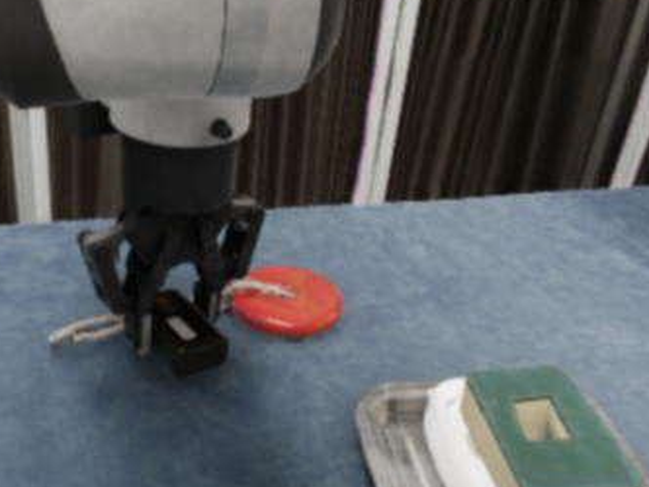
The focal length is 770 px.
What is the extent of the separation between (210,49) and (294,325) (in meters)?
0.321

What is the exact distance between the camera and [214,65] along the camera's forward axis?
34.3cm

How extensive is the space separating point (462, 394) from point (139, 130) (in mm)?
266

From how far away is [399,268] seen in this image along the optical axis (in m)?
0.748

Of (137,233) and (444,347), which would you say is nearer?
(137,233)

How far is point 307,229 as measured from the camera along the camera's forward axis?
797 millimetres

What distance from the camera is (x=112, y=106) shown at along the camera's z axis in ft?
1.517

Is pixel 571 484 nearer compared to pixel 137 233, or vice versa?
pixel 571 484

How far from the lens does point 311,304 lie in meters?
0.647

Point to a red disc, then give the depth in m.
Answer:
[276,292], 0.648 m

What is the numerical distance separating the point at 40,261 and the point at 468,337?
38.4 centimetres

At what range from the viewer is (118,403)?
52.9 centimetres

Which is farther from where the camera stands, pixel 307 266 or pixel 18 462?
pixel 307 266

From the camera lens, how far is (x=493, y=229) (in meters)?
0.849

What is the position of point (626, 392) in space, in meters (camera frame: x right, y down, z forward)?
(0.238, 0.118, 0.618)

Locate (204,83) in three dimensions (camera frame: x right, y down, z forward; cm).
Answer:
(-5.5, -7.3, 35.2)

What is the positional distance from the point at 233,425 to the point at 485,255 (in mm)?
370

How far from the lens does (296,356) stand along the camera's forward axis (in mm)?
603
